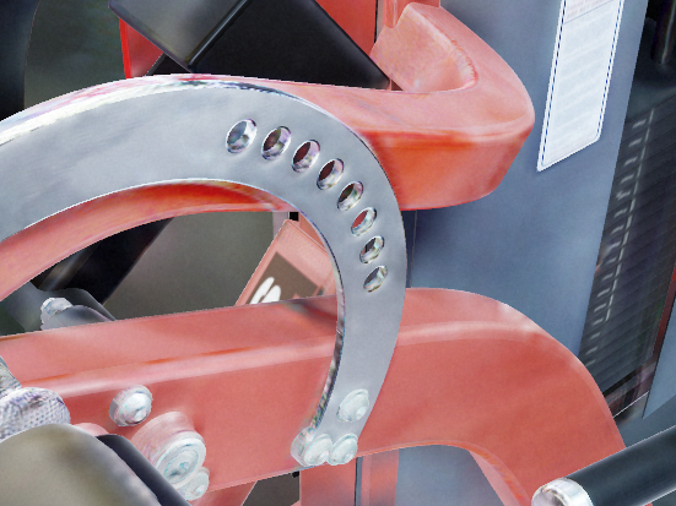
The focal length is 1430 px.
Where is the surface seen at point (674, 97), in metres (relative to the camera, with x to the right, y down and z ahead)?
(0.306, -0.142, 1.321)

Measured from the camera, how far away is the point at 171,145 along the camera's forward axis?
0.619 meters

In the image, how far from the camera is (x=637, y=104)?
1309mm

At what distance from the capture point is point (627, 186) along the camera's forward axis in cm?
135.9

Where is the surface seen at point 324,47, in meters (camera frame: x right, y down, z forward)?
(-0.008, -0.118, 0.830)

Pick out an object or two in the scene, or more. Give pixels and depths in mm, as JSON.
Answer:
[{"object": "black handle", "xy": [588, 488], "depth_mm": 824}]

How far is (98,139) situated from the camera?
1.928 feet

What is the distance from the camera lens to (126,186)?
61.5cm

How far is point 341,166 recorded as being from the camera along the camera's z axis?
0.711 meters

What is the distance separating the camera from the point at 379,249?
77.6 cm

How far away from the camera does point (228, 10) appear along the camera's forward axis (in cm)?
77.3
